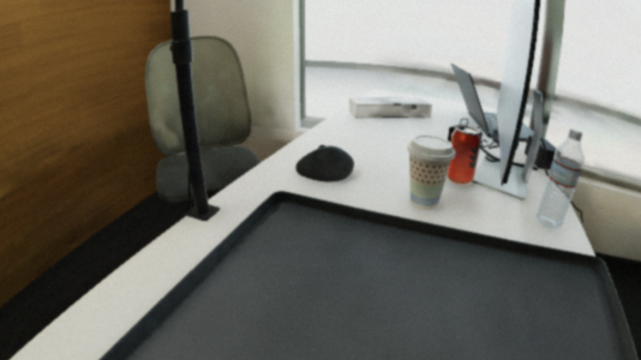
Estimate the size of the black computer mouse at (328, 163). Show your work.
True size ≈ 12.1 cm
Opposite edges: (300, 159), (354, 167)
Size in the image = sqrt((354 - 300)^2 + (167 - 159)^2) = 55 px
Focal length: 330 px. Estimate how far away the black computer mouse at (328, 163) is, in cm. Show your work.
Depth = focal length * true size / size in the image = 330 * 12.1 / 55 = 72.6 cm
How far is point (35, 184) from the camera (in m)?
1.299
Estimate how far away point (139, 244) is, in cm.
167.5
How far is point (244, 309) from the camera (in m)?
0.388
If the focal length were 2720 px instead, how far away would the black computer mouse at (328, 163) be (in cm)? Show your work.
Depth = focal length * true size / size in the image = 2720 * 12.1 / 55 = 598.4 cm
